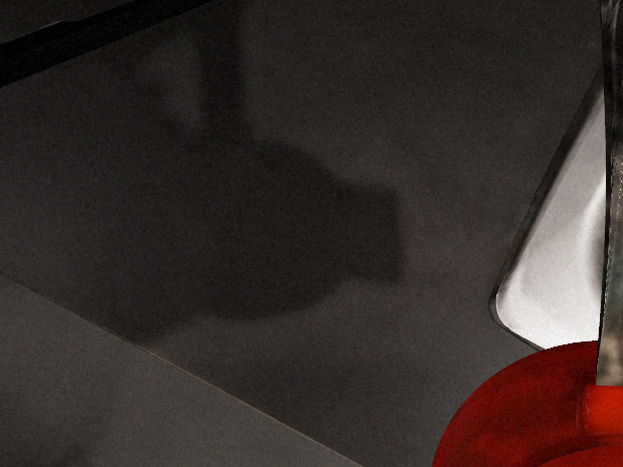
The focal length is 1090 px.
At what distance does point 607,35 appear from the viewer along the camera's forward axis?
117 millimetres

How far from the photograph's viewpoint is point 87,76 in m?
0.35

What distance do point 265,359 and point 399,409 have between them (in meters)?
0.05

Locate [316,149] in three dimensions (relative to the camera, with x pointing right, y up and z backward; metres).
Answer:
(0.001, 0.027, -0.350)

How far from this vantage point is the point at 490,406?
0.15 m

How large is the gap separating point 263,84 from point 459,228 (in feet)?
0.25

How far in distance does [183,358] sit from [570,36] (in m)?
0.16

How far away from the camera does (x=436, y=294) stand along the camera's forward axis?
1.138ft

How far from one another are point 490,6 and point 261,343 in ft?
0.43

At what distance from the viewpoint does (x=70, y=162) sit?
354 mm

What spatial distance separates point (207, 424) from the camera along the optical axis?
1.22 m

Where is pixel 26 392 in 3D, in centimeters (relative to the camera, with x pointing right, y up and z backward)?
(-31.8, -17.7, -122.7)

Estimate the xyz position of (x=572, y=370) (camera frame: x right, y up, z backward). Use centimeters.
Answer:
(3.5, -1.9, -14.6)

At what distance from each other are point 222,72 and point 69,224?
0.07 metres

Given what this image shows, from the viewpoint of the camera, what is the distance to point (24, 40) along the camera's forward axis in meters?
0.11

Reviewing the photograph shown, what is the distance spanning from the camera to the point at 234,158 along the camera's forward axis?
13.82 inches

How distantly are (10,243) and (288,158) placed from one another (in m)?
0.09

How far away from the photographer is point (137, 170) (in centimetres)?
35.2
